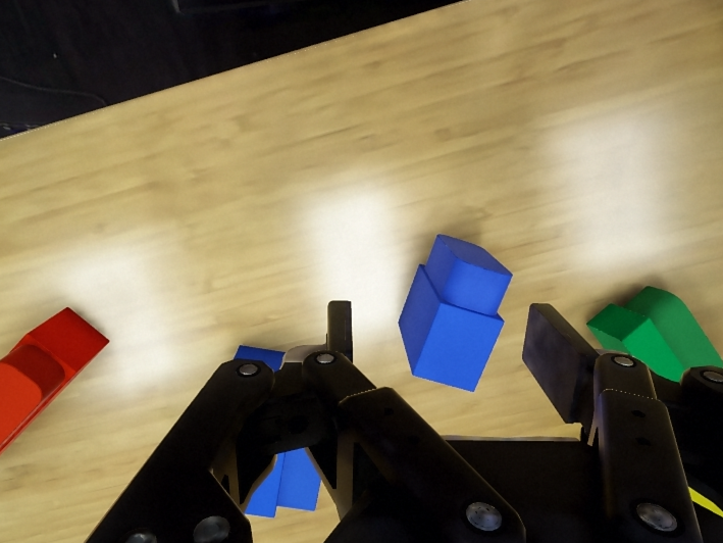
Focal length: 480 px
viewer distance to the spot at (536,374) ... 0.157 m
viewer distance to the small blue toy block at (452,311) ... 0.215 m
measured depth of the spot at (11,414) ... 0.228 m
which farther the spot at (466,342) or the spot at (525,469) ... the spot at (466,342)
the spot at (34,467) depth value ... 0.306 m
